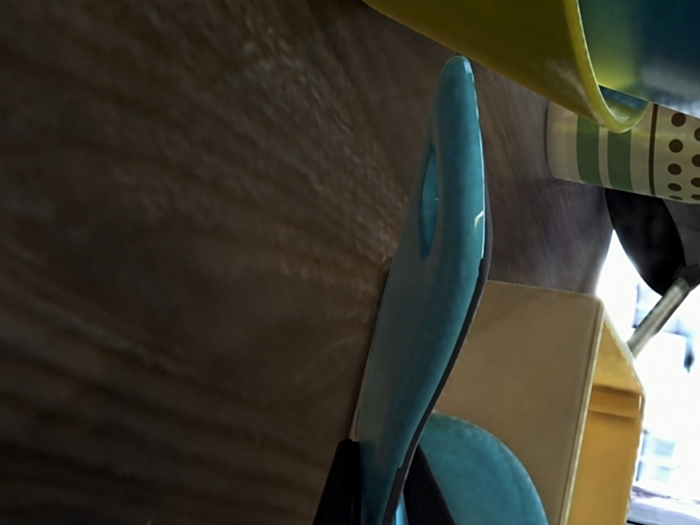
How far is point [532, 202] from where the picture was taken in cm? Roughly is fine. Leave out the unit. 38
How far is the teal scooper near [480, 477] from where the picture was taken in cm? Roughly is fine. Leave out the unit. 14
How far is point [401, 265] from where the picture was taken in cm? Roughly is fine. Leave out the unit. 9
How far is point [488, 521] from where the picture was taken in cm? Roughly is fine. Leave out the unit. 13
